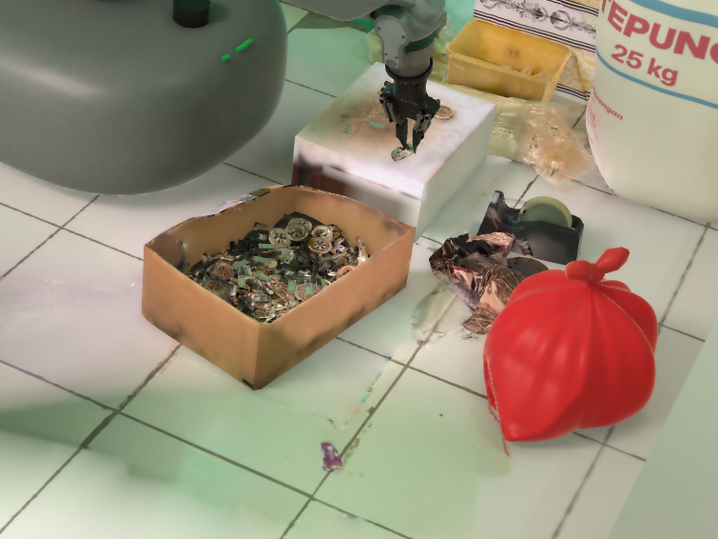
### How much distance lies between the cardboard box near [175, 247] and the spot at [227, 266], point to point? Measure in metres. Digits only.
0.09

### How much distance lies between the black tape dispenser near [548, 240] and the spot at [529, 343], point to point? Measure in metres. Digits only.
0.38

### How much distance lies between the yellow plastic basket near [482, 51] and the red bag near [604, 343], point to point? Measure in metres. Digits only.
0.97

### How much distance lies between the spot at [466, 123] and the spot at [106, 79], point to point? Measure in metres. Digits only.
0.62

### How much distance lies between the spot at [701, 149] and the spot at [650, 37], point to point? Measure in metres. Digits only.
0.21

